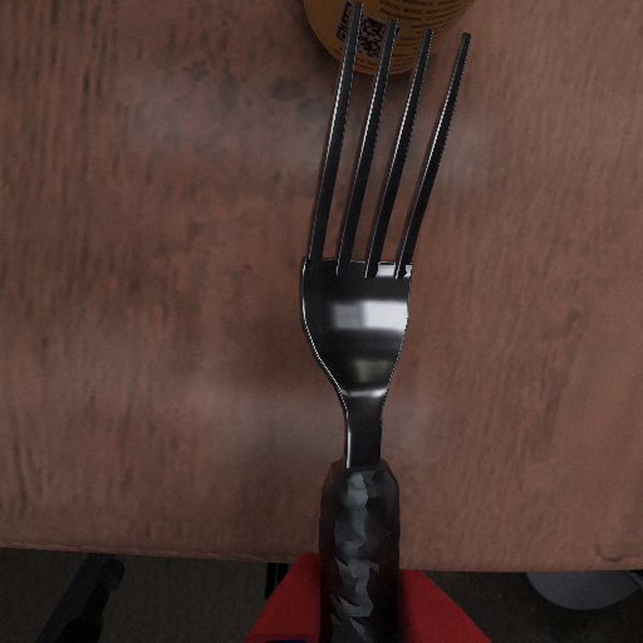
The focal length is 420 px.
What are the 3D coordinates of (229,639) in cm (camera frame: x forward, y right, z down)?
(98.9, -21.7, 74.8)

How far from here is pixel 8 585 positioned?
904mm

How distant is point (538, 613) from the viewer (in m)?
1.094

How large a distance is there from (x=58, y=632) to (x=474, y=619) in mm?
980

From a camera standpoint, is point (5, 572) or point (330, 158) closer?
point (330, 158)

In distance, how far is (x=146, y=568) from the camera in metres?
0.939

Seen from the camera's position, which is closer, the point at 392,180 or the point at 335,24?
the point at 392,180

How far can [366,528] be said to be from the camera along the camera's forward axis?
8.5cm

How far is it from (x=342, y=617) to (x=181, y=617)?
1.123m

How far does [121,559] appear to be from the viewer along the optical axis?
0.928 meters

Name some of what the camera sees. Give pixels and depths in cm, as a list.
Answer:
- fork (339,318): 9.3 cm

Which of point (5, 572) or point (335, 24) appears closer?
point (335, 24)

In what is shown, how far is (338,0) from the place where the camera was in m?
0.113

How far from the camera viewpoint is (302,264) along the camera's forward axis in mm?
87

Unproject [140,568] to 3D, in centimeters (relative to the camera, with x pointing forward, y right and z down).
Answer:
(93.7, -40.4, 54.9)

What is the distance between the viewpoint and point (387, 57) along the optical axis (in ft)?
0.241

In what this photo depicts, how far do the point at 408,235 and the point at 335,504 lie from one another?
59 millimetres
